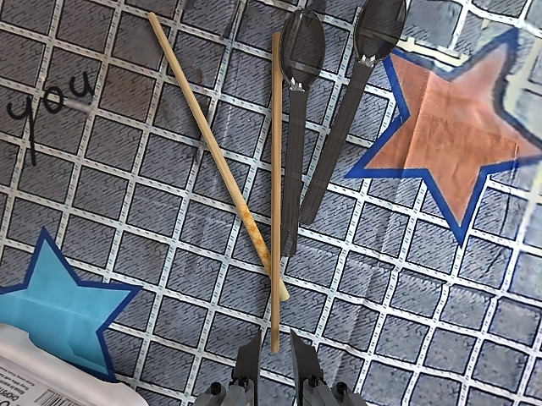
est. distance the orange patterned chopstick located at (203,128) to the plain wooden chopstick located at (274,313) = 14.9 centimeters
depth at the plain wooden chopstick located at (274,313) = 20.0 centimeters
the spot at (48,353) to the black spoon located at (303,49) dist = 31.0 centimeters
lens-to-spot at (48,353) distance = 21.1 centimeters
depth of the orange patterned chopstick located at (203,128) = 20.0 centimeters
